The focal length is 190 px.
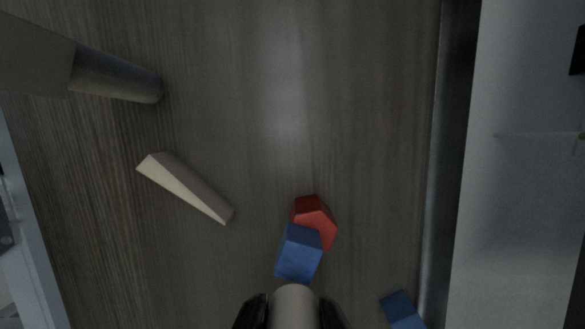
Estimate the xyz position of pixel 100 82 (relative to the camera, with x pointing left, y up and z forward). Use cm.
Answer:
(12.3, 5.3, 12.3)

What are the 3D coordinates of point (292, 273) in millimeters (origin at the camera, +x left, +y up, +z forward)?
(0, -78, 137)

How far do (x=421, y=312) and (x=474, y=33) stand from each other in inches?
11.12

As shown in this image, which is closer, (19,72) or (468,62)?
(19,72)

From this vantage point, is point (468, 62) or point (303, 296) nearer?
point (303, 296)

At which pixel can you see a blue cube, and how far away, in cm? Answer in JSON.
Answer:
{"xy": [291, 261], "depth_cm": 13.6}

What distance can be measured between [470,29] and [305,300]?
0.801ft

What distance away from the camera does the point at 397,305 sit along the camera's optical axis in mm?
205

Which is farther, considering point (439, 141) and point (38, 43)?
point (439, 141)

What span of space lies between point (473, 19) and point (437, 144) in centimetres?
10.6

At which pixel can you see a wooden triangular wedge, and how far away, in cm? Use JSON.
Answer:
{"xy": [207, 198], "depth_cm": 18.0}

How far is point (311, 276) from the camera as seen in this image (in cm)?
13.7

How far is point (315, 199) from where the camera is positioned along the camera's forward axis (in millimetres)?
183

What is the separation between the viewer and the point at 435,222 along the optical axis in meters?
0.195

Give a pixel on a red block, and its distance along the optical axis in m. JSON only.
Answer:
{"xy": [311, 204], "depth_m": 0.173}

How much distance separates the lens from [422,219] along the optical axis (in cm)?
19.8

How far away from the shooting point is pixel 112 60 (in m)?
0.131

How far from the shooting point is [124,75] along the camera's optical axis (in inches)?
5.43

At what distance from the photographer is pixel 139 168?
0.165 metres

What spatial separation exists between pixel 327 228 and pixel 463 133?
0.154 meters
